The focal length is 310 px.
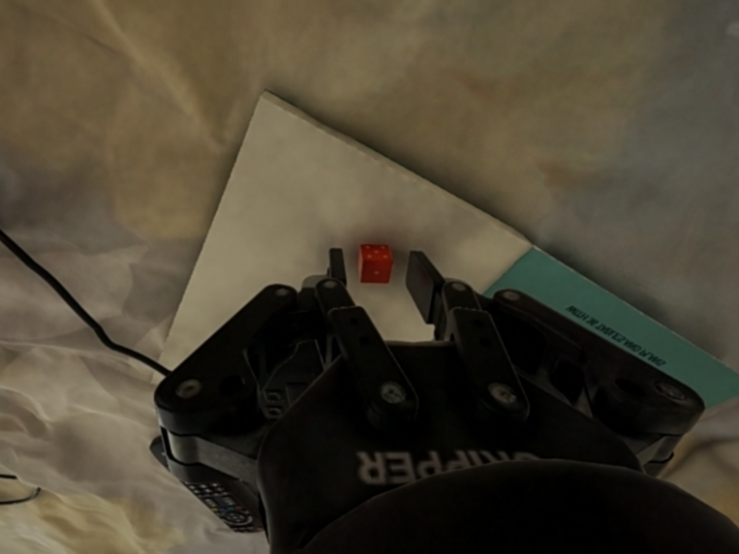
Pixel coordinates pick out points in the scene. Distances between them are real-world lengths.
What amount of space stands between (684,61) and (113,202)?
0.996 feet

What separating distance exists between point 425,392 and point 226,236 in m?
0.13

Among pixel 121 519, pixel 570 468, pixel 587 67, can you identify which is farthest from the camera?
pixel 121 519

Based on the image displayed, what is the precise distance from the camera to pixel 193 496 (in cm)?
41.5

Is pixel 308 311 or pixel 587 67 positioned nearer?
pixel 308 311

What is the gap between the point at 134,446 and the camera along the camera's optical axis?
1.131 feet

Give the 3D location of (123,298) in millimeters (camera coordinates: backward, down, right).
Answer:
(-204, 14, -175)

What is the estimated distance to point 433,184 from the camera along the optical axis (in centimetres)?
16.8

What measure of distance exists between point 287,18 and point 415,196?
101 millimetres

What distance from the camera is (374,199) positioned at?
155mm

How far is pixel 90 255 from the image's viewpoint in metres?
0.18

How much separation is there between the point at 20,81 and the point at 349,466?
213mm

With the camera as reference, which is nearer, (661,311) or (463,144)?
(463,144)

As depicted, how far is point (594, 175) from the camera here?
18.4 centimetres

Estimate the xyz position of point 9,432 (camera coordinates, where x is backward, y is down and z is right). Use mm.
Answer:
(-296, 155, -367)

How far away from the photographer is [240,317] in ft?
0.32

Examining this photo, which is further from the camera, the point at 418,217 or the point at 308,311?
the point at 418,217

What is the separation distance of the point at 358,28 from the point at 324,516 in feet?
0.56

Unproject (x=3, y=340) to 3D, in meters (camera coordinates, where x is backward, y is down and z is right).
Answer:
(-0.210, 0.046, -0.275)

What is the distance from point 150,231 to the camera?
167mm

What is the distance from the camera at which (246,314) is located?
0.329 ft

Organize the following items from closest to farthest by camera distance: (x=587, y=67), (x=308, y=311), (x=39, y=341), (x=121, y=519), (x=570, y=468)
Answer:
(x=570, y=468)
(x=308, y=311)
(x=587, y=67)
(x=39, y=341)
(x=121, y=519)

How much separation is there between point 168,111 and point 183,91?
2.2cm
